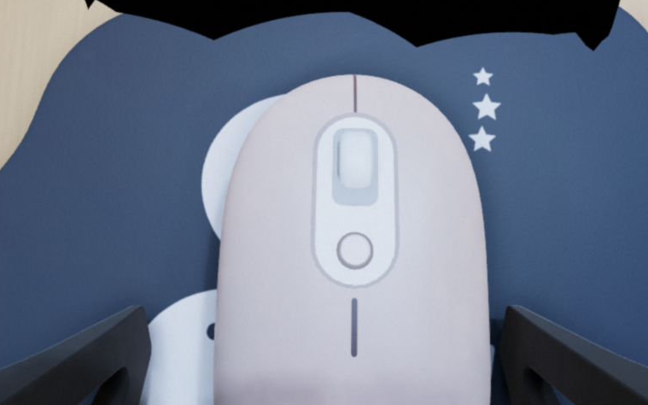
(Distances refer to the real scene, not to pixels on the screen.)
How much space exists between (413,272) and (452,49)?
7.0cm

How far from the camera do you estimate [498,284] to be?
132 mm

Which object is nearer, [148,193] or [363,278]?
[363,278]

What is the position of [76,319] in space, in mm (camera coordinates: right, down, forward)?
(-63, 30, 132)

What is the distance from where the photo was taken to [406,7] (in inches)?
0.67

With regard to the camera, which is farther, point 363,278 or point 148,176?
point 148,176

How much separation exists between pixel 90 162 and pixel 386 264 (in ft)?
0.28

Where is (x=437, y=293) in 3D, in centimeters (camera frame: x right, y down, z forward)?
(2.3, 1.9, 10.5)

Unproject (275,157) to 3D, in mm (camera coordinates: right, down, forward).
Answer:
(-11, -10, 113)

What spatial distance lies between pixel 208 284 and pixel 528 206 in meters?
0.09

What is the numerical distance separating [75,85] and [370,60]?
0.266ft

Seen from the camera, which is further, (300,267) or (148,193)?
(148,193)

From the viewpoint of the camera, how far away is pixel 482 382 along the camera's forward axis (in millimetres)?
105

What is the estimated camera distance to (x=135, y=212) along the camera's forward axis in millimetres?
136

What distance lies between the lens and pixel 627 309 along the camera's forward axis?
131 mm

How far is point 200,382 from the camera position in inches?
5.08

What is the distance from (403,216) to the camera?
10.8 cm

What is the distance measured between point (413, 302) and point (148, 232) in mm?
72

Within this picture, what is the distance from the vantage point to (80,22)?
0.15 m

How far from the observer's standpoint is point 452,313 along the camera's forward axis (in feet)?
0.34

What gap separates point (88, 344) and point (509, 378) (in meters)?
0.09
